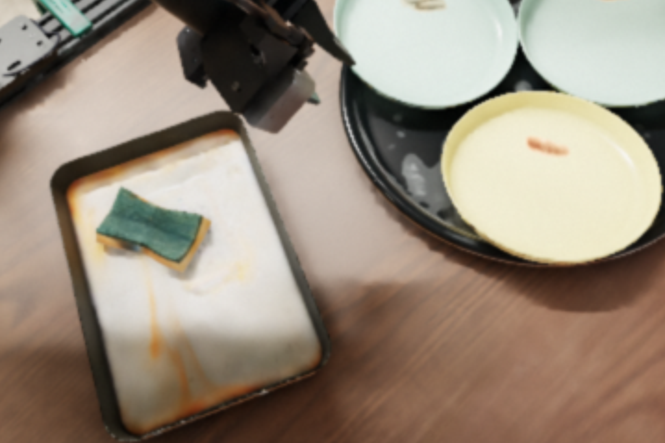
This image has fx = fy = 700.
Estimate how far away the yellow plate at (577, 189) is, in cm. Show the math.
Actual size ≈ 18.6 cm
Opposite edges: (452, 128), (648, 226)
Size in pixels = √((648 - 452)² + (226 - 128)²) = 219 px
Distance from the camera = focal length × actual size / size in pixels = 700 × 18.6 / 219 = 59.5 cm
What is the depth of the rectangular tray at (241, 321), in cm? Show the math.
Actual size ≈ 26.1 cm
Opposite edges: (125, 142), (227, 407)
Size in pixels = √((227 - 125)² + (407 - 142)²) = 284 px
Distance from the camera = focal length × actual size / size in pixels = 700 × 26.1 / 284 = 64.3 cm
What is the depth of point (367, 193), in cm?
65.4
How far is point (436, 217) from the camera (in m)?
0.627
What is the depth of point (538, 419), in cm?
55.3
